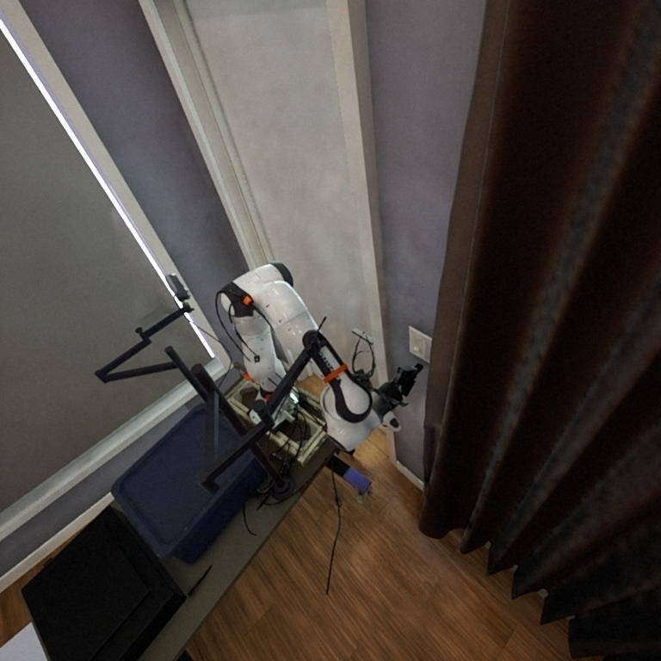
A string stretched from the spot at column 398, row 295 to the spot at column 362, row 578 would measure 142.9 centimeters.
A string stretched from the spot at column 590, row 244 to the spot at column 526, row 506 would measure 90.0 centimeters.
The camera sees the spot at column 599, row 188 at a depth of 44.2 centimeters.
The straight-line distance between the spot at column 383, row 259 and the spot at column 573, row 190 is 54.0 centimeters.
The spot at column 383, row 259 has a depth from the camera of 103.9 centimeters.
